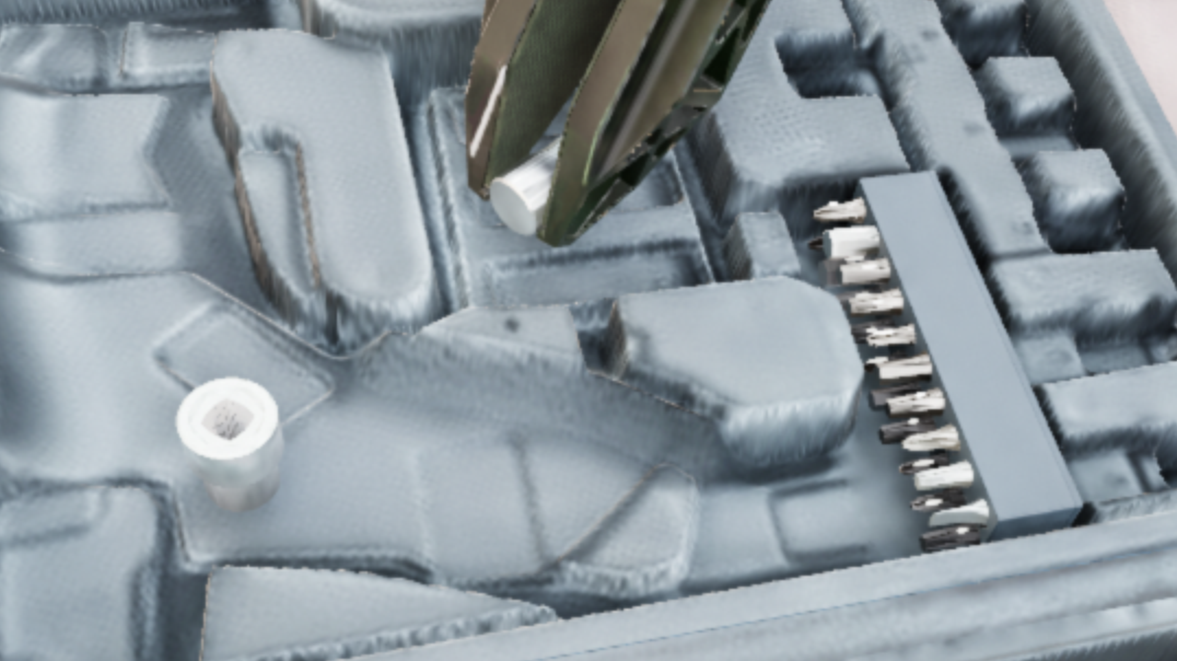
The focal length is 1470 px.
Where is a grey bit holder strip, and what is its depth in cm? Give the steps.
Location: (1014, 482)
Edge pixels: (898, 383), (1006, 335)
Span in the image = √((1006 - 898)² + (383 - 335)²) = 118 px
Actual span ≈ 2.3 cm
Distance from the camera = focal length × actual span / span in the image = 1470 × 2.3 / 118 = 28.7 cm
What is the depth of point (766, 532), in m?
0.271
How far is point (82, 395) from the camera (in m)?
0.266
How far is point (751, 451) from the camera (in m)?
0.277
